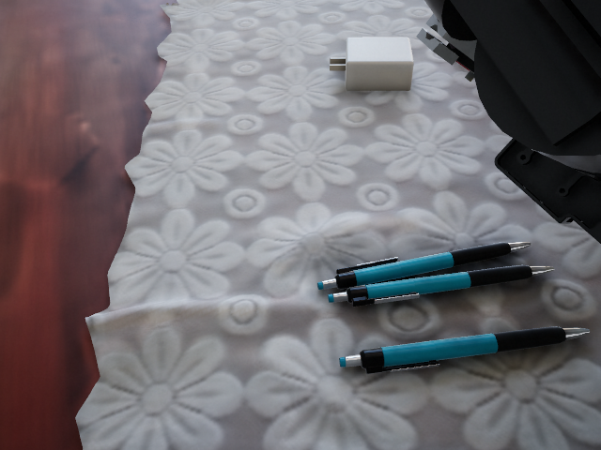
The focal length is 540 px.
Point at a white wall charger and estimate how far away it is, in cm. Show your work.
Pixel: (363, 59)
Edge pixels: (345, 64), (414, 64)
Apparent size = 414 - 345 = 69 px
Actual size: about 6.0 cm
Depth = focal length * actual size / apparent size = 540 * 6.0 / 69 = 47.0 cm
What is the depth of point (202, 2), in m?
0.644
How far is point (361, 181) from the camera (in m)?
0.409
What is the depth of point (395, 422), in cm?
27.5
